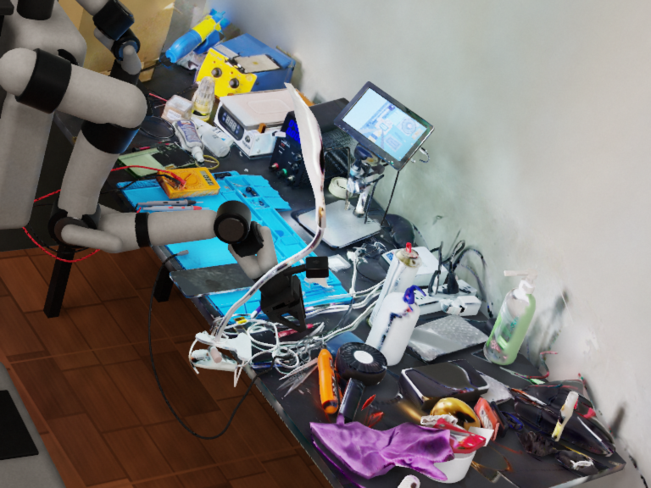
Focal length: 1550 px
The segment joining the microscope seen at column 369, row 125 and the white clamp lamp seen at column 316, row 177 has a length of 0.35 metres.
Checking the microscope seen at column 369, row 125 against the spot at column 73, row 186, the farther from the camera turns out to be the microscope seen at column 369, row 125.
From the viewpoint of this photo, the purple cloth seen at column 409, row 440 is 2.66 metres away.
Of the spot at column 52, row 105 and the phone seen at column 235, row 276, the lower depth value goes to the spot at column 52, row 105.
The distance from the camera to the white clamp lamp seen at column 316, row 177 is 2.81 metres.
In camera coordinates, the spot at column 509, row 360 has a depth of 3.01 metres.
